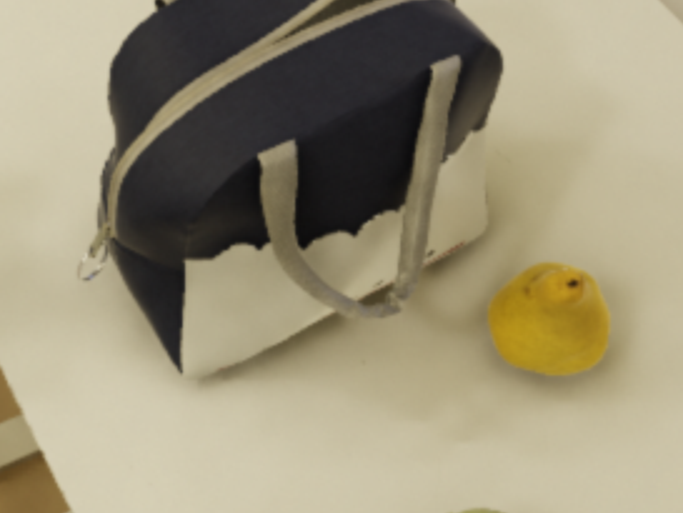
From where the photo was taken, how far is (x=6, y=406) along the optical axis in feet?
5.285

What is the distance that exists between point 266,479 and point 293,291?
116 mm

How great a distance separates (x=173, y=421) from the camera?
772 millimetres

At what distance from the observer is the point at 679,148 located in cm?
93.2

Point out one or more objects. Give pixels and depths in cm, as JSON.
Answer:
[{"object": "lunch bag", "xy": [271, 198], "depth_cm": 65.1}, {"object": "yellow pear", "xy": [521, 319], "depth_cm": 77.2}]

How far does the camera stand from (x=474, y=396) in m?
0.800

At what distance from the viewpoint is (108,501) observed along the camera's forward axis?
0.740 m

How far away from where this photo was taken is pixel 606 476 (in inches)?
30.56

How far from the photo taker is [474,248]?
0.866m

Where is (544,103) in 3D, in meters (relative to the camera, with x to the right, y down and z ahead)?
(0.146, -0.111, 0.947)

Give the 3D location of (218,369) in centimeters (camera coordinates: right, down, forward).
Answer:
(-7.7, 7.0, 78.4)

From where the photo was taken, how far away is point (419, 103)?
2.245 feet
